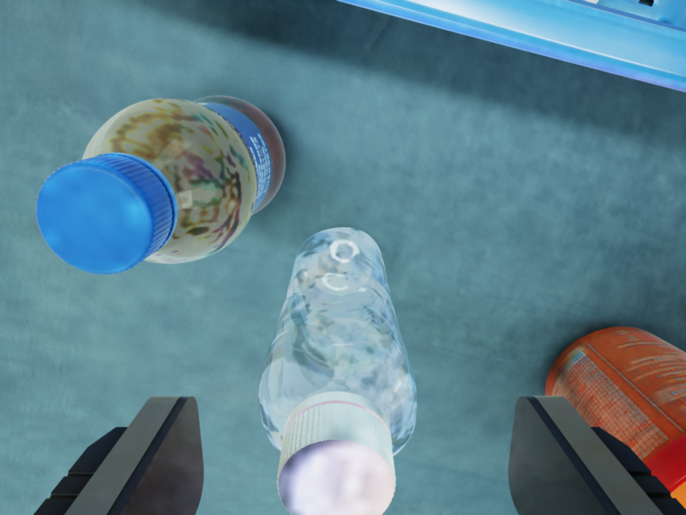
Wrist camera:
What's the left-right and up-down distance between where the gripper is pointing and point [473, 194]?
right 75 mm; up 16 mm

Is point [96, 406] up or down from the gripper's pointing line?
down

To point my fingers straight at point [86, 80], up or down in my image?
up

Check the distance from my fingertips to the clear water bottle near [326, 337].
approx. 64 mm

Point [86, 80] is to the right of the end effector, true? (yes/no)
no

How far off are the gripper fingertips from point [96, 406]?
approx. 303 mm

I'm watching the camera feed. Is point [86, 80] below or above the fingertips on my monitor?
above

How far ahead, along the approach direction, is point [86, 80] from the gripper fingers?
approx. 202 mm

